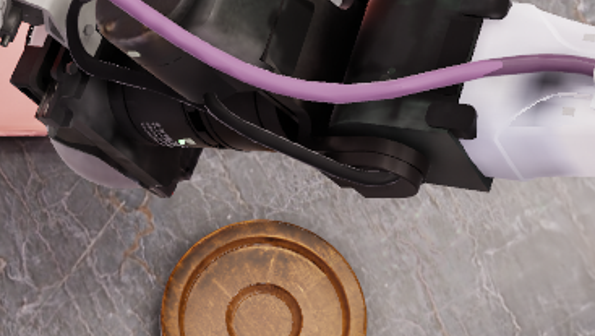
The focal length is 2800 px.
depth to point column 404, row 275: 1.51 metres.
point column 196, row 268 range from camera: 1.49 metres.
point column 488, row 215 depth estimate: 1.53 metres.
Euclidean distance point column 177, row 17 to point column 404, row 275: 0.40 metres.
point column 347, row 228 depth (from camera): 1.52 metres.
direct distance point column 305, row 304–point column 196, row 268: 0.06 metres.
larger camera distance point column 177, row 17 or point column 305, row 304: Point column 305, row 304.
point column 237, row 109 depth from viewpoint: 1.21 metres.
